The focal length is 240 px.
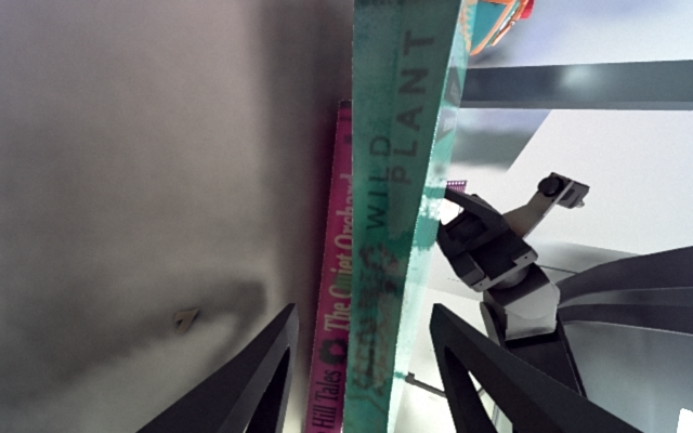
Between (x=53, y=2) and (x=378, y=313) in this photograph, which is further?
(x=378, y=313)

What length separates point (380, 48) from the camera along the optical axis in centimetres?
6.3

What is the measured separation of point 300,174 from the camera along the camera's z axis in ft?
0.353

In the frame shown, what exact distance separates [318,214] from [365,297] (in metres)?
0.055

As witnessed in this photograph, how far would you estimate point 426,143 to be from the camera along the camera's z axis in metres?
0.066

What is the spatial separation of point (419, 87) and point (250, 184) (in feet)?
0.193

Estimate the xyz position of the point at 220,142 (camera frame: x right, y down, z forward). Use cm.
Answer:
(-3.5, -2.1, 6.7)

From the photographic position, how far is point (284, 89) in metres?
0.088

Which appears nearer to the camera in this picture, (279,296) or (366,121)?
(366,121)

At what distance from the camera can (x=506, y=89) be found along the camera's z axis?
1177 mm

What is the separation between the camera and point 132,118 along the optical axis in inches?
1.87

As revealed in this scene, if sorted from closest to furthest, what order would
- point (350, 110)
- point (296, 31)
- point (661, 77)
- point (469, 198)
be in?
point (296, 31)
point (350, 110)
point (469, 198)
point (661, 77)

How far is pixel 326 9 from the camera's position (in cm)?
10.5

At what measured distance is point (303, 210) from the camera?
115 millimetres

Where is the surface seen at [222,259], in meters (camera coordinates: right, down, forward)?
(-0.039, 0.013, 0.074)

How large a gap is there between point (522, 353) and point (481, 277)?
0.152 meters

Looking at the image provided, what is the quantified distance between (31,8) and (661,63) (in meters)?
1.809
